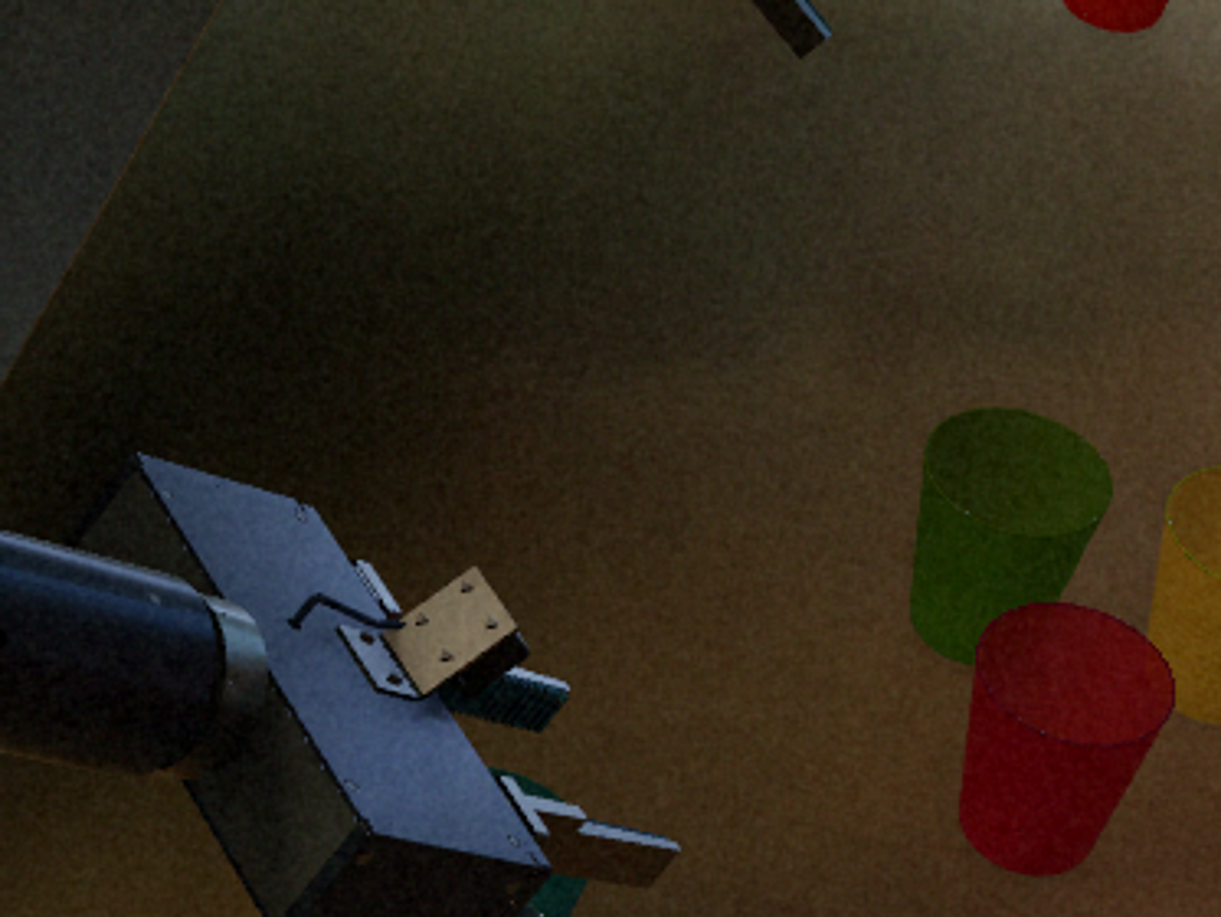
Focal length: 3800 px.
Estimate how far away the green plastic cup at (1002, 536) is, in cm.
146.7
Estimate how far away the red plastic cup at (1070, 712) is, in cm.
141.3
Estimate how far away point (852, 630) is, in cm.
149.9
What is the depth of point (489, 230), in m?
1.648
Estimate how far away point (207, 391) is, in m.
1.531
